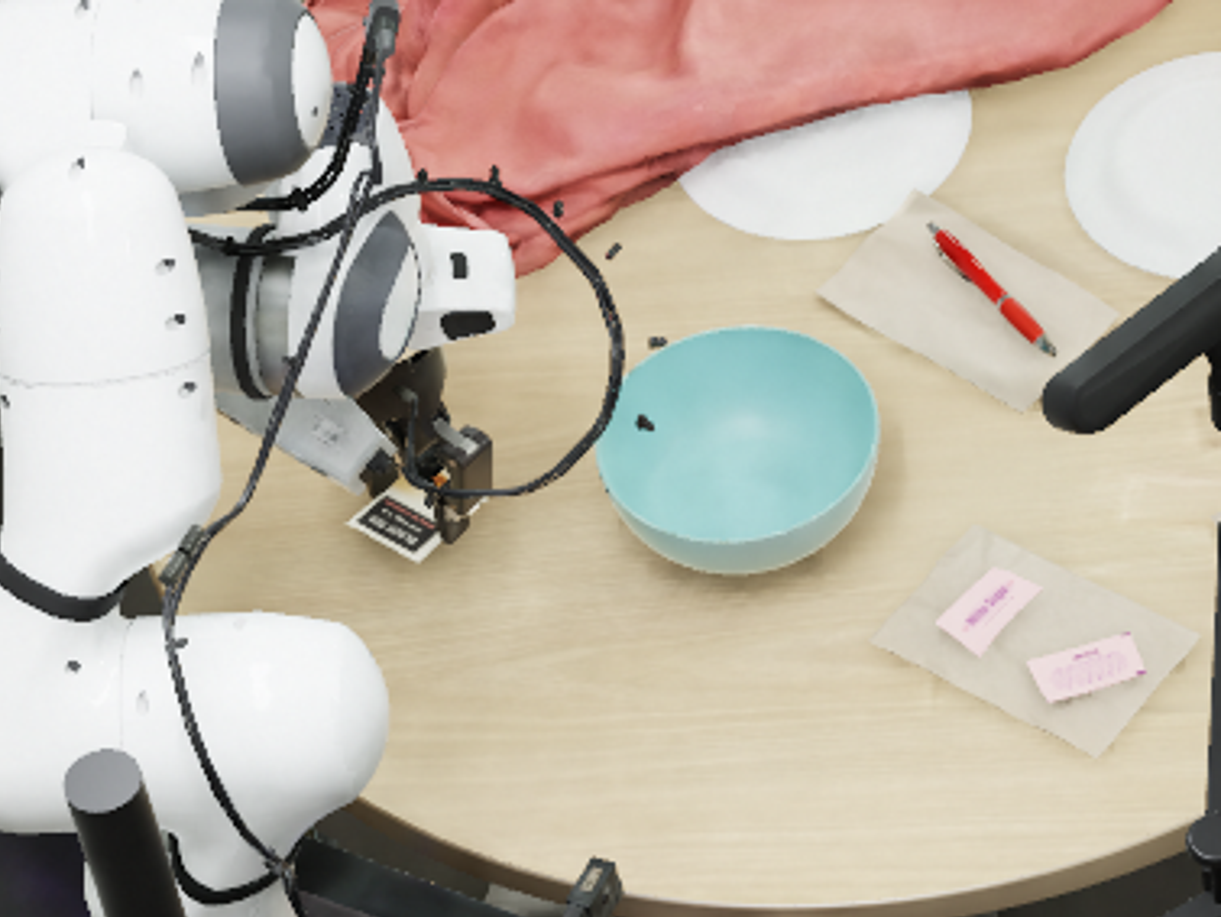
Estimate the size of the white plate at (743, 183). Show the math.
True size ≈ 17.0 cm
Edges: (706, 213), (968, 139)
Apparent size = √((968 − 706)² + (213 − 139)²) = 272 px
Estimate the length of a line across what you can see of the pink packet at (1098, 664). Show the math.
True size ≈ 6.1 cm
Edges: (1036, 682), (1136, 654)
Apparent size = √((1136 − 1036)² + (682 − 654)²) = 104 px
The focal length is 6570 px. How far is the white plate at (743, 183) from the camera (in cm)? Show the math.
Depth = focal length × true size / apparent size = 6570 × 17.0 / 272 = 410.6 cm
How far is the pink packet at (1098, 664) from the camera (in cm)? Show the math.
Depth = focal length × true size / apparent size = 6570 × 6.1 / 104 = 385.4 cm
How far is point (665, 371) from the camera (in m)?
4.00
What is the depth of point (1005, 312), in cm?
402.6
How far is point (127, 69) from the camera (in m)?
3.34
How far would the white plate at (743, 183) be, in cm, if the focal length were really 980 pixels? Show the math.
Depth = focal length × true size / apparent size = 980 × 17.0 / 272 = 61.2 cm
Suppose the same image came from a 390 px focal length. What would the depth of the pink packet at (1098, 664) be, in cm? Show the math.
Depth = focal length × true size / apparent size = 390 × 6.1 / 104 = 22.9 cm
